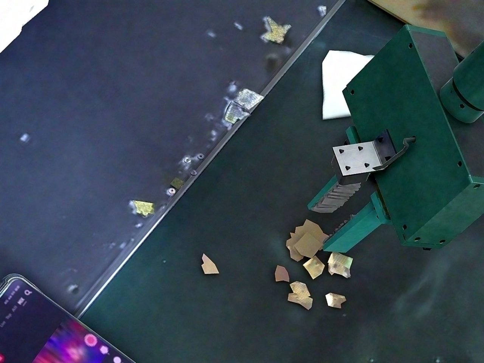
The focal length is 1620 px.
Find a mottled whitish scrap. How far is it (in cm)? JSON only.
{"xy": [250, 96], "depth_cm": 141.5}
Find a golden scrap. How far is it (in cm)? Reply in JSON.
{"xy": [314, 262], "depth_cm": 135.9}
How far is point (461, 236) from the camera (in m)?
1.41
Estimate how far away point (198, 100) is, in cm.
140.3
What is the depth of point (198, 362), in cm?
128.1
